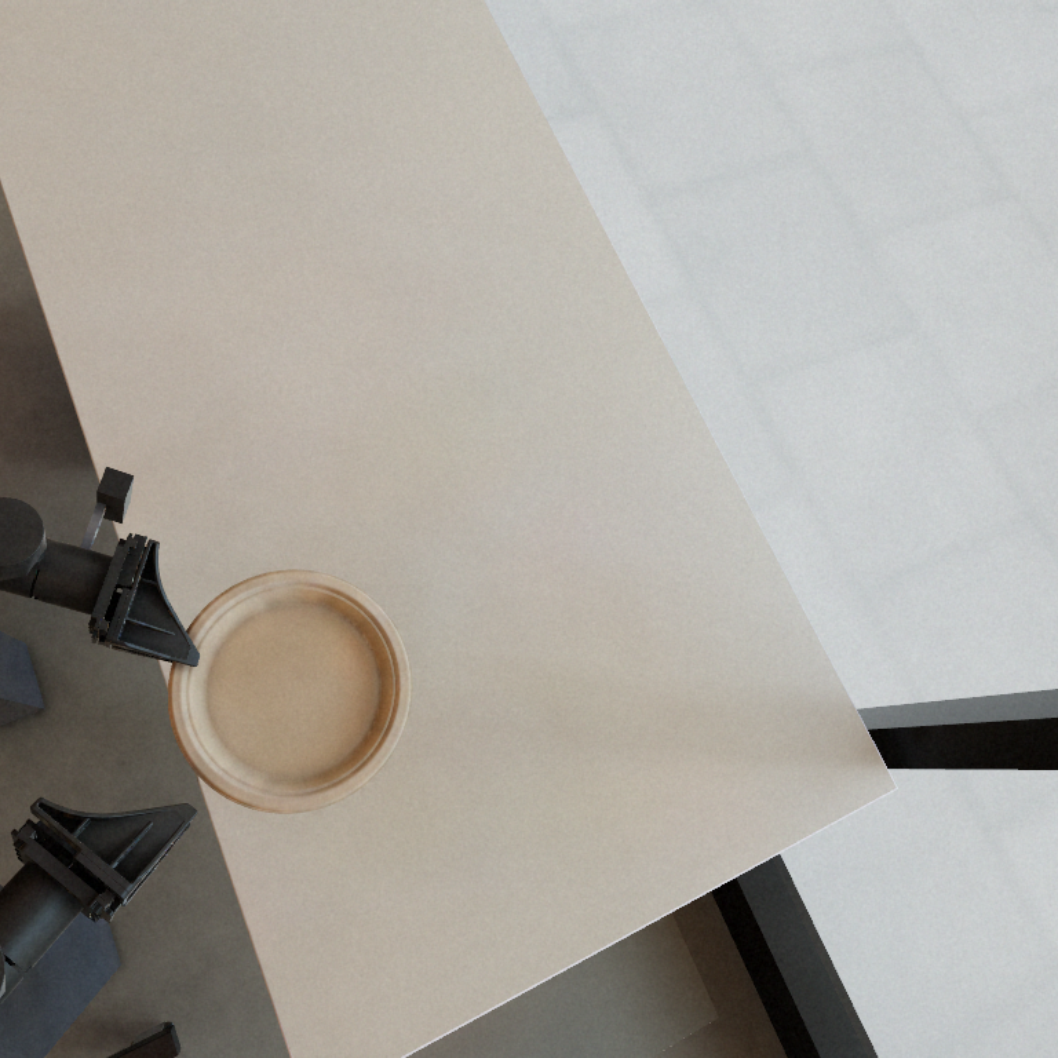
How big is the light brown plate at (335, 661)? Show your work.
True size: about 22.7 cm
Opposite edges: (201, 779), (377, 603)
Apparent size = sqrt((377 - 201)^2 + (779 - 603)^2) = 249 px
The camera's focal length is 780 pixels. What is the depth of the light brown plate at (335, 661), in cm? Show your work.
Depth = focal length * true size / apparent size = 780 * 22.7 / 249 = 71.1 cm
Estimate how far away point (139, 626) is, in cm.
71.8
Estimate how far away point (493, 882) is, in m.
0.890
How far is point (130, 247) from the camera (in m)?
1.047
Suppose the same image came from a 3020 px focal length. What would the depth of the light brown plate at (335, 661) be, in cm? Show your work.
Depth = focal length * true size / apparent size = 3020 * 22.7 / 249 = 275.3 cm
